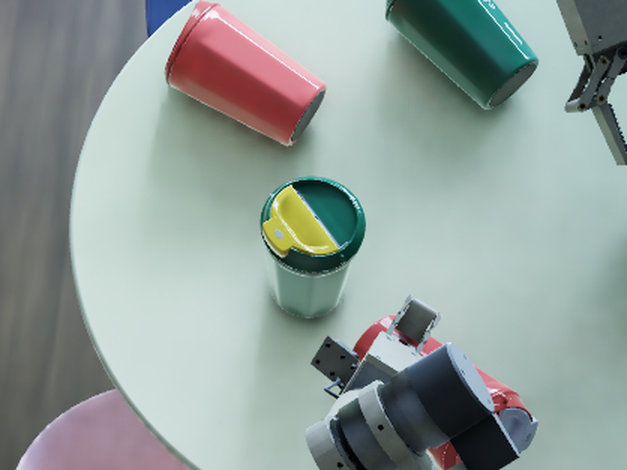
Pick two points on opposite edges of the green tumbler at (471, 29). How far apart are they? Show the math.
True size ≈ 7.6 cm
Edge pixels: (436, 65), (496, 5)
Size in the image = √((496 - 436)² + (65 - 5)²) = 85 px
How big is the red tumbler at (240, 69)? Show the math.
True size ≈ 13.7 cm
Edge pixels: (186, 41), (317, 110)
Size in the image = √((317 - 186)² + (110 - 41)²) = 148 px
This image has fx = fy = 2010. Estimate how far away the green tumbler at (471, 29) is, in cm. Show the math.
Depth = focal length × true size / size in the image = 2010 × 7.6 / 85 = 179.7 cm
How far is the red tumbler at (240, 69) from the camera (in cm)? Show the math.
Depth = focal length × true size / size in the image = 2010 × 13.7 / 148 = 186.1 cm
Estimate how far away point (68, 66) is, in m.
2.674
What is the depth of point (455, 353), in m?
1.351
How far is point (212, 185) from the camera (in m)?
1.829
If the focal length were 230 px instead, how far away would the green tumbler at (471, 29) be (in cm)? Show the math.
Depth = focal length × true size / size in the image = 230 × 7.6 / 85 = 20.6 cm
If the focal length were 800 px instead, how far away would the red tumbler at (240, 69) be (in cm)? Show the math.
Depth = focal length × true size / size in the image = 800 × 13.7 / 148 = 74.1 cm
